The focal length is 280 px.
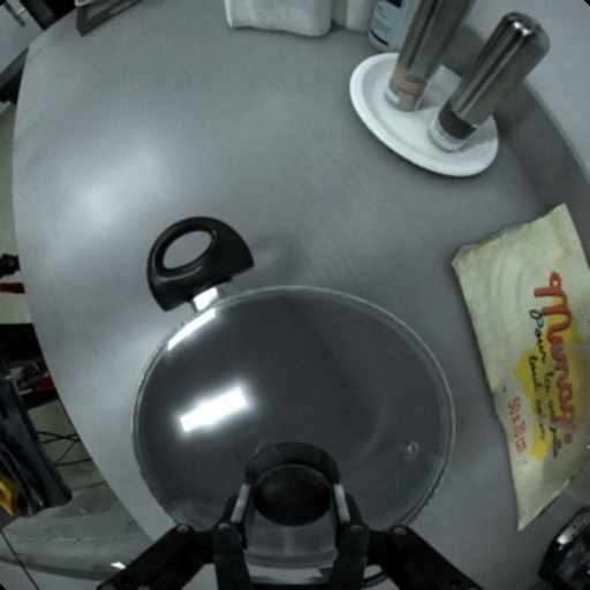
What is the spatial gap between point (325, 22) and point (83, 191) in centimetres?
45.1

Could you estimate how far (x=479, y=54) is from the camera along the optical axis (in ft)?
0.531

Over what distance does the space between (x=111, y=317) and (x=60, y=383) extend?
145 mm

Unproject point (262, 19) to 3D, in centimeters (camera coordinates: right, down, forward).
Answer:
(-5.2, -43.9, 30.0)

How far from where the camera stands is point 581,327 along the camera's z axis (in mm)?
287

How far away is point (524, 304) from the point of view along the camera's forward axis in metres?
0.294

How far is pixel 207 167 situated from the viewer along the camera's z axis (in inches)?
12.26

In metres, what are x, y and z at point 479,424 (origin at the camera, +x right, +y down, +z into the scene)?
(0.240, 0.168, 0.289)

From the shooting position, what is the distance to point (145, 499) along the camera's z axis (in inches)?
11.19

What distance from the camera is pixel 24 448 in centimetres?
25.0

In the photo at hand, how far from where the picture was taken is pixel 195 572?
0.079m

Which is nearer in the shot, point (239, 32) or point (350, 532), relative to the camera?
point (350, 532)

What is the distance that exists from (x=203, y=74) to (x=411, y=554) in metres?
0.534

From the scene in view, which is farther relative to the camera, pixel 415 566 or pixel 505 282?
pixel 505 282

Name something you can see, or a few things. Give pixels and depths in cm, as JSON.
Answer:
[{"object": "yellow printed cloth", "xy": [514, 281], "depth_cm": 29.6}, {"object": "grinder", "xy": [458, 130], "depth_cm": 26.0}, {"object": "black pot", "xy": [216, 269], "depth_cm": 19.4}]

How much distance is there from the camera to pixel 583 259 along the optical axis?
265 mm

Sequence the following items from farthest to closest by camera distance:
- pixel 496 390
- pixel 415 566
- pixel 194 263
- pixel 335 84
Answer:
pixel 335 84
pixel 496 390
pixel 194 263
pixel 415 566

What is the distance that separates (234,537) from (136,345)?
0.880 feet
